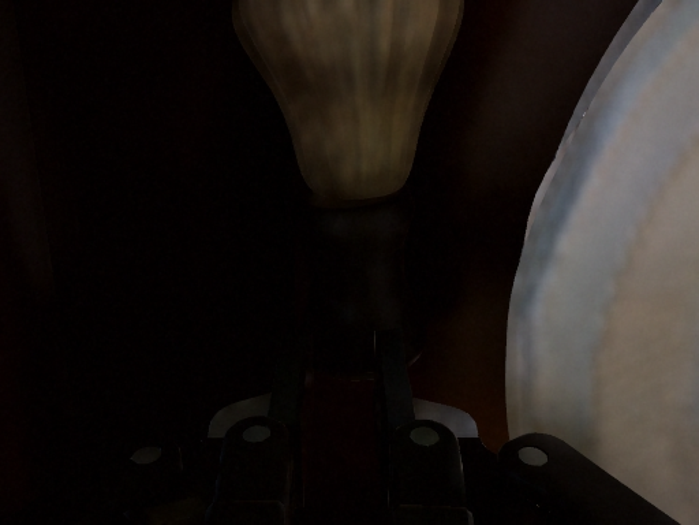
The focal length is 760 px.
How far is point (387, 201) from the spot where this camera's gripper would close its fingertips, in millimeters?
41

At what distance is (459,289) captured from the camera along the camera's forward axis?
21.3cm

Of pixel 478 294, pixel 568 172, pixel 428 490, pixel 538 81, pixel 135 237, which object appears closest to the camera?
pixel 428 490

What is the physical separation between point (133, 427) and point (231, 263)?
0.164ft

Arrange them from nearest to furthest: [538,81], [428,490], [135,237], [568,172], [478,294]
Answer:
[428,490], [568,172], [135,237], [538,81], [478,294]

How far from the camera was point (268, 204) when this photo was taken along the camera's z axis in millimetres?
214

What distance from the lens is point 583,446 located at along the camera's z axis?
160 mm

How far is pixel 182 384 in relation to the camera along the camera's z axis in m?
0.190

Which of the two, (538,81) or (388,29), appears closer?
(388,29)

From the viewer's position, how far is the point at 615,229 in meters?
0.142

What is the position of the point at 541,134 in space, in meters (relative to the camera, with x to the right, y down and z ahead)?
(0.048, -0.032, 0.190)

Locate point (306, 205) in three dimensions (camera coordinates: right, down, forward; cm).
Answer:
(-1.0, -1.4, 18.5)

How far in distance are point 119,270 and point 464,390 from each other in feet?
0.359

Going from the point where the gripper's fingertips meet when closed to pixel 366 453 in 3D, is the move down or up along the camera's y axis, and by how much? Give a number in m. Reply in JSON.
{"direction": "down", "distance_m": 0.037}

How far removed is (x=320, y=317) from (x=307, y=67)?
0.066 metres

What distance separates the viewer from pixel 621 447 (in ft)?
0.534

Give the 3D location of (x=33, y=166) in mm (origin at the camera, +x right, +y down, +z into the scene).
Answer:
(-52, -16, 124)

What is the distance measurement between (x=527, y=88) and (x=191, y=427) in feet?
0.397

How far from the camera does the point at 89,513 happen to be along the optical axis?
0.118m

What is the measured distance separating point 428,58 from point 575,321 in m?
0.064

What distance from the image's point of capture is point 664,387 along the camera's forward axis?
163 mm

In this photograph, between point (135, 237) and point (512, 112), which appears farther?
point (512, 112)

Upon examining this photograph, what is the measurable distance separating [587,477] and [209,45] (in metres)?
0.124

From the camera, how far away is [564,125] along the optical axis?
18.7cm

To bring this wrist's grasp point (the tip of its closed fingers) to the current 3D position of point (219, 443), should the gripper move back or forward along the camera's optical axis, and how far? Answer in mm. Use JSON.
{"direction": "back", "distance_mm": 39}

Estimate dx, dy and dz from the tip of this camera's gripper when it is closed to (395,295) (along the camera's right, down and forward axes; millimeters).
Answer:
(13, -16, 13)
